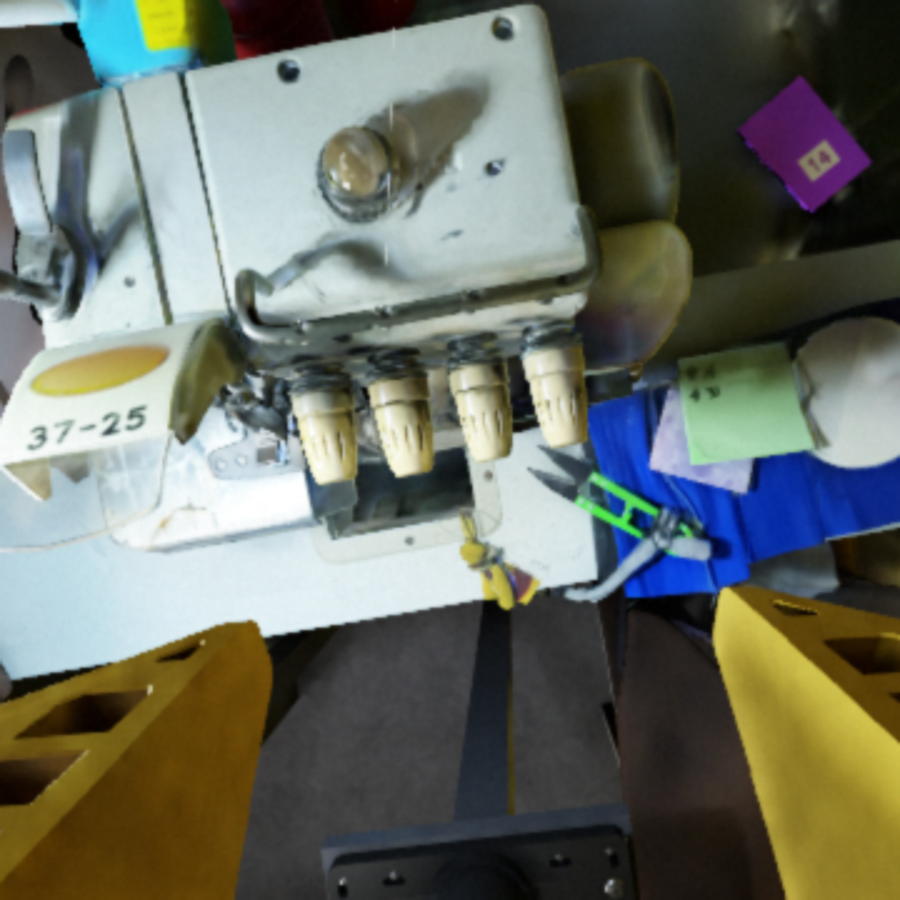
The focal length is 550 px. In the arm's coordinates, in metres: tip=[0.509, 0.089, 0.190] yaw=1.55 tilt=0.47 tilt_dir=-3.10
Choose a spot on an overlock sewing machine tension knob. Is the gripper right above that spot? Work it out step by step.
Overlock sewing machine tension knob: pixel (326, 416)
Going straight down, the gripper lands at: (503, 477)
Offset right in the picture ≈ -0.059 m
Offset up in the picture ≈ 0.042 m
Picture right, in the arm's axes = (cos(yaw), sin(yaw)) = (cos(1.55), sin(1.55)) = (0.021, 1.000)
Picture up, in the arm's axes = (-sin(yaw), cos(yaw)) = (-1.000, 0.021)
Move = offset right × picture right + offset up × picture up = -0.059 × (0.021, 1.000) + 0.042 × (-1.000, 0.021) = (-0.043, -0.058) m
New position = tip + move = (0.509, 0.089) + (-0.043, -0.058) = (0.466, 0.031) m
Distance to move = √((-0.043)² + (-0.058)²) = 0.072 m
Lined up (within 0.02 m)? 0.072 ≥ 0.02, so no
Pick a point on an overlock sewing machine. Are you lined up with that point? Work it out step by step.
Overlock sewing machine: pixel (218, 253)
Going straight down, the gripper lands at: (503, 477)
Offset right in the picture ≈ -0.087 m
Offset up in the picture ≈ 0.096 m
Picture right, in the arm's axes = (cos(yaw), sin(yaw)) = (cos(1.55), sin(1.55)) = (0.021, 1.000)
Picture up, in the arm's axes = (-sin(yaw), cos(yaw)) = (-1.000, 0.021)
Move = offset right × picture right + offset up × picture up = -0.087 × (0.021, 1.000) + 0.096 × (-1.000, 0.021) = (-0.098, -0.085) m
New position = tip + move = (0.509, 0.089) + (-0.098, -0.085) = (0.411, 0.004) m
Distance to move = √((-0.098)² + (-0.085)²) = 0.130 m
Lined up (within 0.02 m)? 0.130 ≥ 0.02, so no
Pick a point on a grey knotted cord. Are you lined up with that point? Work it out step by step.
Grey knotted cord: pixel (598, 591)
Going straight down, the gripper lands at: (503, 477)
Offset right in the picture ≈ 0.060 m
Offset up in the picture ≈ -0.080 m
Picture right, in the arm's axes = (cos(yaw), sin(yaw)) = (cos(1.55), sin(1.55)) = (0.021, 1.000)
Picture up, in the arm's axes = (-sin(yaw), cos(yaw)) = (-1.000, 0.021)
Move = offset right × picture right + offset up × picture up = 0.060 × (0.021, 1.000) + (-0.080) × (-1.000, 0.021) = (0.081, 0.058) m
New position = tip + move = (0.509, 0.089) + (0.081, 0.058) = (0.590, 0.147) m
Distance to move = √(0.081² + 0.058²) = 0.100 m
Lined up (within 0.02 m)? 0.100 ≥ 0.02, so no
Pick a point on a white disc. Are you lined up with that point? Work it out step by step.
White disc: pixel (873, 363)
Going straight down, the gripper lands at: (503, 477)
Offset right in the picture ≈ 0.246 m
Offset up in the picture ≈ 0.060 m
Picture right, in the arm's axes = (cos(yaw), sin(yaw)) = (cos(1.55), sin(1.55)) = (0.021, 1.000)
Picture up, in the arm's axes = (-sin(yaw), cos(yaw)) = (-1.000, 0.021)
Move = offset right × picture right + offset up × picture up = 0.246 × (0.021, 1.000) + 0.060 × (-1.000, 0.021) = (-0.055, 0.247) m
New position = tip + move = (0.509, 0.089) + (-0.055, 0.247) = (0.454, 0.336) m
Distance to move = √((-0.055)² + 0.247²) = 0.253 m
Lined up (within 0.02 m)? 0.253 ≥ 0.02, so no
